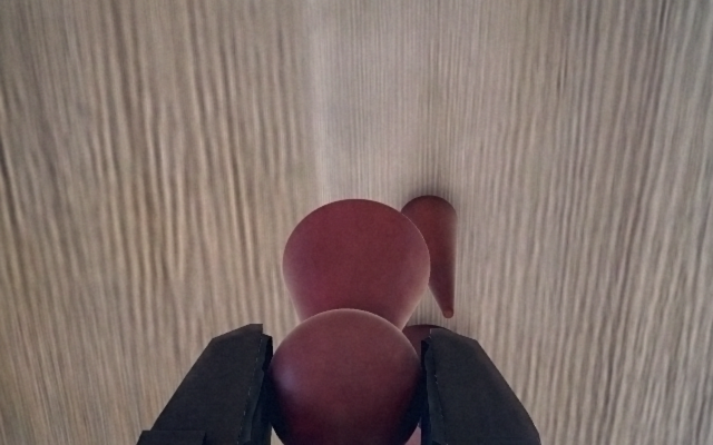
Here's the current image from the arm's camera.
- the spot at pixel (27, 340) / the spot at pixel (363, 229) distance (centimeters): 20
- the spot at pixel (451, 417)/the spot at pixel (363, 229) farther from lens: spot at pixel (363, 229)
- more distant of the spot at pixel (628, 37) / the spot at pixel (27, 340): spot at pixel (27, 340)
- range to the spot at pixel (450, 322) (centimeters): 32
